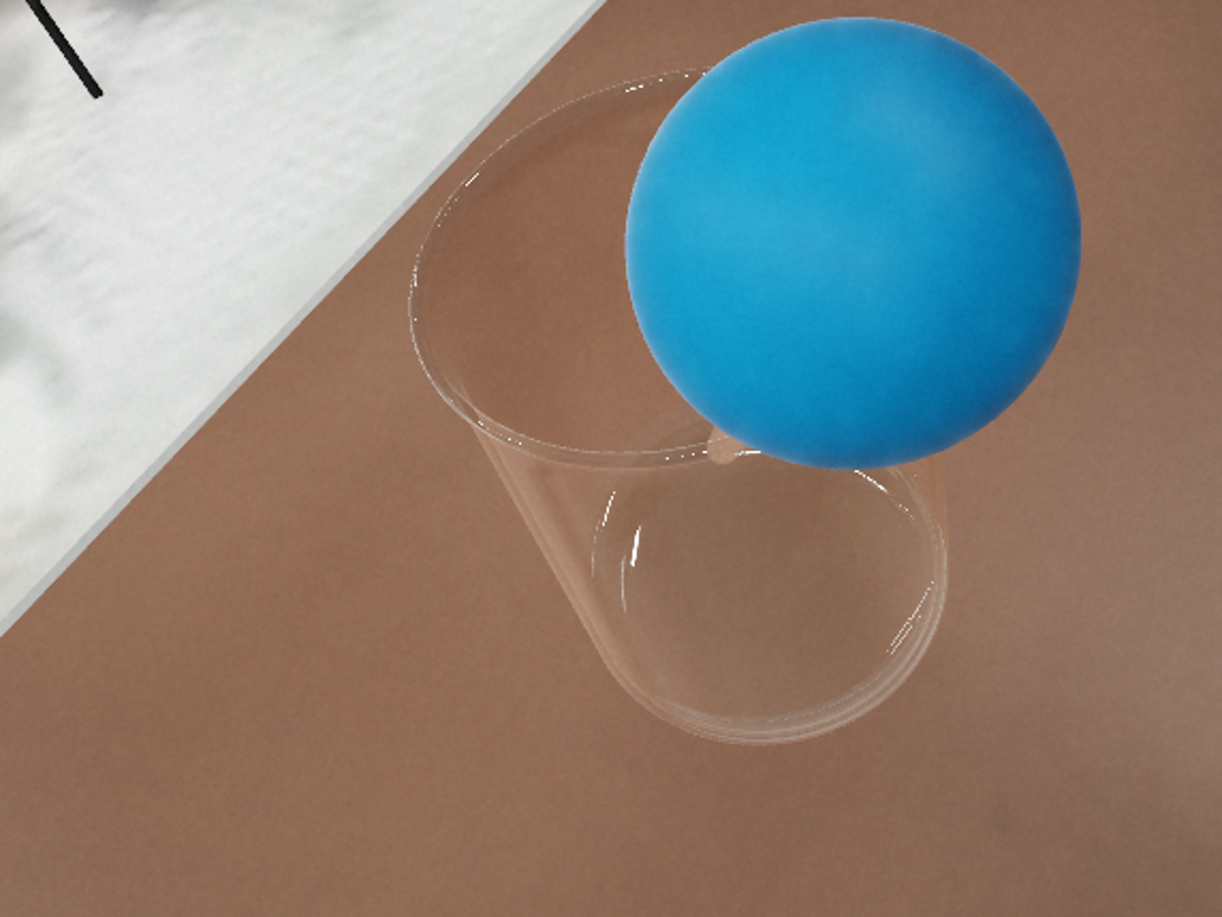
Operator: To pick up the blue sphere @ (851, 300), how wide is it across? Round it. Don't use digits.
Robot: Three centimetres.
